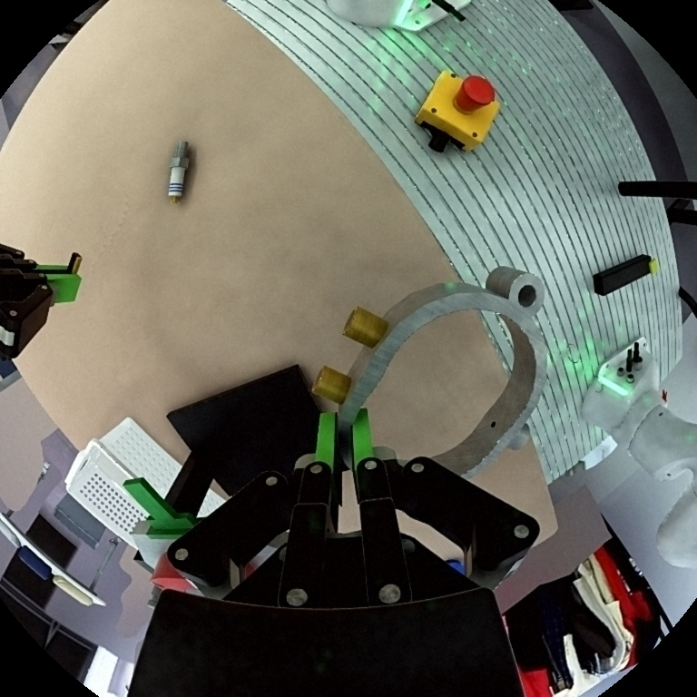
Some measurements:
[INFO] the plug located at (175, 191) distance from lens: 20 cm
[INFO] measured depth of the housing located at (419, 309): 12 cm
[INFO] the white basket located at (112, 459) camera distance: 24 cm
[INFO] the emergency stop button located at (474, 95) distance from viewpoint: 20 cm
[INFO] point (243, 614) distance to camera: 3 cm
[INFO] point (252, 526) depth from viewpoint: 11 cm
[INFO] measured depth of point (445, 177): 32 cm
